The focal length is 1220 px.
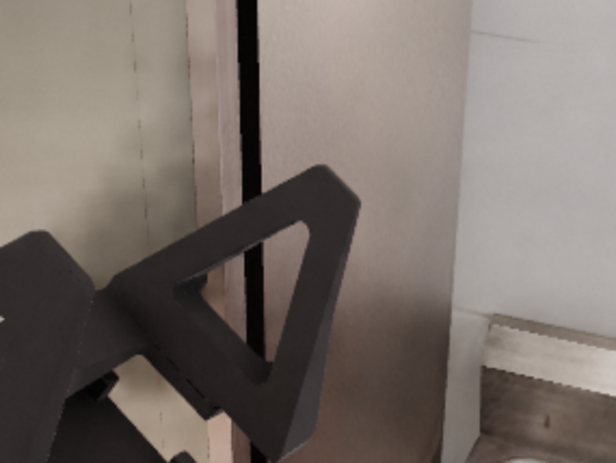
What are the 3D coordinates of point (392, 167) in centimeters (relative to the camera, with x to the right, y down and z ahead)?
(6.0, -4.5, 86.2)

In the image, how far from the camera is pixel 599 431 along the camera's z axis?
117.7cm

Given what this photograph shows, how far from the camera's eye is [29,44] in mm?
584

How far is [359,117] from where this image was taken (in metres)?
0.767

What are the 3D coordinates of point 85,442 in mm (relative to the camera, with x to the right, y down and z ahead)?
(-57, 55, 328)

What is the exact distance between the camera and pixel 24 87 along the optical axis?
1.957 feet

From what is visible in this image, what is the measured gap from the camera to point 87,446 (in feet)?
1.073

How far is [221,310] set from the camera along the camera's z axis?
617 mm

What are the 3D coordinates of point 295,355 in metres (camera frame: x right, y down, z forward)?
(-0.003, 0.032, 0.316)

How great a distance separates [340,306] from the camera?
800mm

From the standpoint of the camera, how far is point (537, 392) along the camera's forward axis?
1.188 meters

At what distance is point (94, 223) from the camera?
620mm
